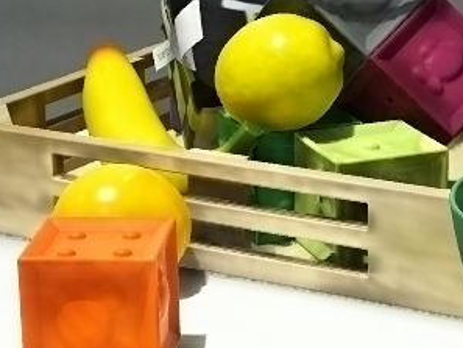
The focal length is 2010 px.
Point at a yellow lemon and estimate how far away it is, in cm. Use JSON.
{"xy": [292, 61], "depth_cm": 89.5}
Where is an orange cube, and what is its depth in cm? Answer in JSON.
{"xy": [103, 289], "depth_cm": 76.7}
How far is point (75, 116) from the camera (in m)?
1.048
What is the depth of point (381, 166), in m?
0.876
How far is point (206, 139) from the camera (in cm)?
100.0
